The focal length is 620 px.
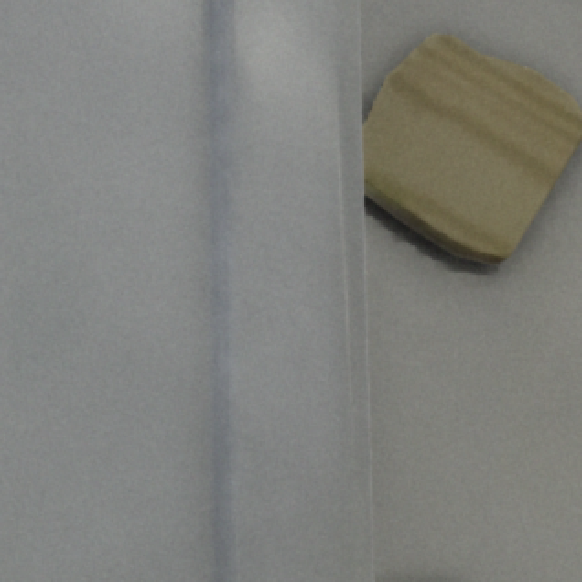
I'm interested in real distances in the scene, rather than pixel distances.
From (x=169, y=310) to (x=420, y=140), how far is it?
15.7cm

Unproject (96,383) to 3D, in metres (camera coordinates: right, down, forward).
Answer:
(-0.031, 0.015, 0.094)

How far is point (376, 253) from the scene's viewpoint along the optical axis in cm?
23.1

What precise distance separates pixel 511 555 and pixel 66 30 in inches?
8.15

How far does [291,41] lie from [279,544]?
78 mm

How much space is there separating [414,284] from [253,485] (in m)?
0.15

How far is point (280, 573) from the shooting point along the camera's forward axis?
87mm

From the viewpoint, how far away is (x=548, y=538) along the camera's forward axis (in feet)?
0.71

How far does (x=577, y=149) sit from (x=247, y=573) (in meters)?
0.21

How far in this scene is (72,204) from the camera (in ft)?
0.33

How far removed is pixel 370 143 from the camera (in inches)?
9.05

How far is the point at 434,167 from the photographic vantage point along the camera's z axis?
23.0cm

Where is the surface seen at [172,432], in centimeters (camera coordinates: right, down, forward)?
(-1.9, 2.3, 9.4)

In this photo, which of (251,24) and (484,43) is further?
(484,43)

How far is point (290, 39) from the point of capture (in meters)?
0.10

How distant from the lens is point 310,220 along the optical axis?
0.326 ft

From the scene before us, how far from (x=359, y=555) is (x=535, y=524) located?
0.15 m

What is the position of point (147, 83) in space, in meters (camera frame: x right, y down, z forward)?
(-0.024, -0.034, 0.105)

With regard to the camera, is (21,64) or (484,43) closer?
(21,64)

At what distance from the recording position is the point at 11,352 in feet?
0.30
